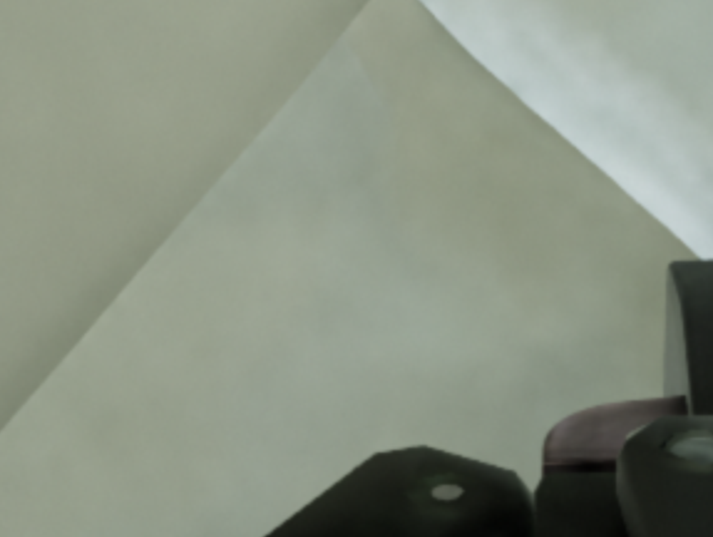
Say whether point (x=674, y=381) sits closer to the lens than point (x=431, y=331) does. True or false?
=> true
Camera-to-point (x=473, y=215) range?
=> approximately 19.8 centimetres
Guess how far point (x=649, y=341) is from the lens.
=> approximately 19.9 centimetres
What distance is point (x=58, y=182) from the camera at?
=> approximately 20.9 centimetres
